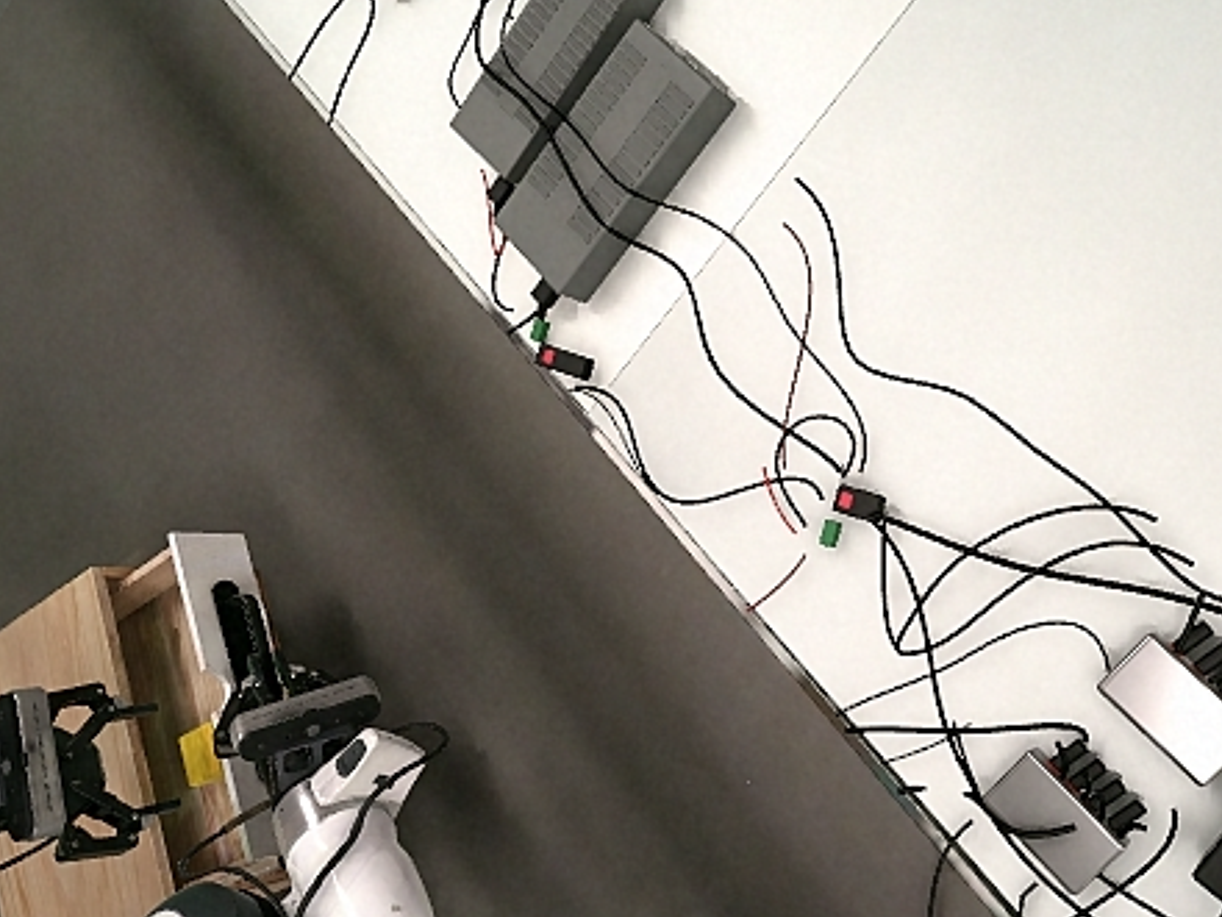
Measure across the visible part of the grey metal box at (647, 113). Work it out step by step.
Physical span ≈ 15.4 cm
Opposite edges: (586, 195), (688, 59)
Span in the image = √((688 − 586)² + (195 − 59)²) = 170 px
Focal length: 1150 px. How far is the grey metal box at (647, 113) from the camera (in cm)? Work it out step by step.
Distance = focal length × physical span / span in the image = 1150 × 15.4 / 170 = 104.2 cm
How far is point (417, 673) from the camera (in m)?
1.201
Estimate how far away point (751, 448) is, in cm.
103.4
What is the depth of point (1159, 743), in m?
0.829
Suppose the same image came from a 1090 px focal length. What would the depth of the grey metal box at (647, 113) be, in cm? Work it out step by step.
Distance = focal length × physical span / span in the image = 1090 × 15.4 / 170 = 98.7 cm
